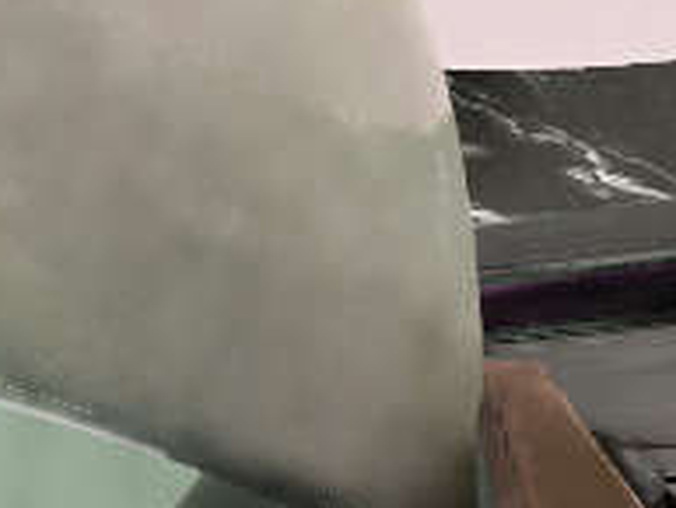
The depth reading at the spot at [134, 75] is 4.2 in.
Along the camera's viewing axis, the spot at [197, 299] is 4.2 in out.
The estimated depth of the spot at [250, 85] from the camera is 4.4 in.
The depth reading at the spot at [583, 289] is 16.2 in.
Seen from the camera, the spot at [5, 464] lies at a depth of 7.4 in.
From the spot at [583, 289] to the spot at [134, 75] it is 12.2 in.
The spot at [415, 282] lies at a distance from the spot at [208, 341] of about 0.8 in.
